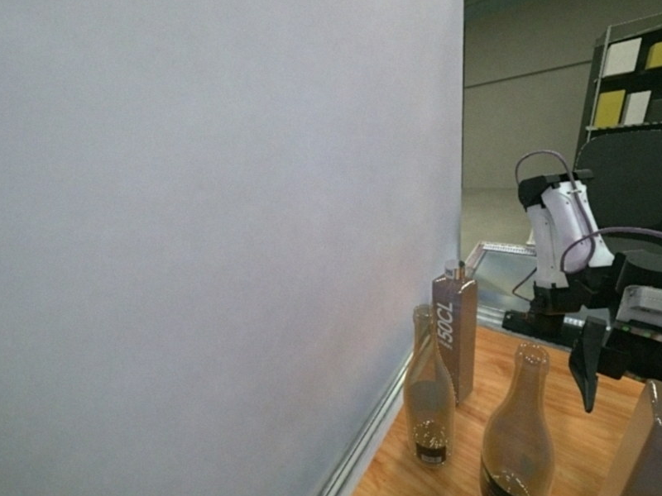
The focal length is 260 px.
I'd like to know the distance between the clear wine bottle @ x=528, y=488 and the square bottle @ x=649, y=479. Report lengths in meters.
0.12 meters
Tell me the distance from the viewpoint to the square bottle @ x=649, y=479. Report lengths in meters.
0.19 meters
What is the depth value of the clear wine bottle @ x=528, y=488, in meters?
0.27 meters
